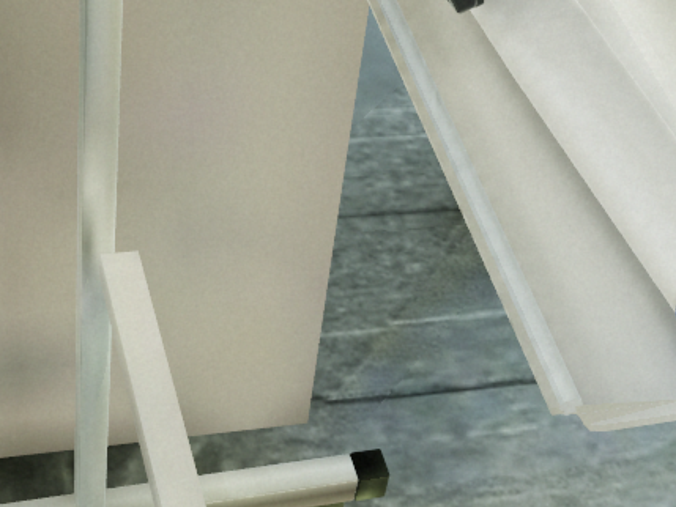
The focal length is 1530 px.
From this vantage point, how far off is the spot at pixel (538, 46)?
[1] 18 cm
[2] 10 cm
1

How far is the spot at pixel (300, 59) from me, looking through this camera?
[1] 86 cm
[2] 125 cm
1

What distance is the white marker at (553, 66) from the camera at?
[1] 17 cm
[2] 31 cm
1

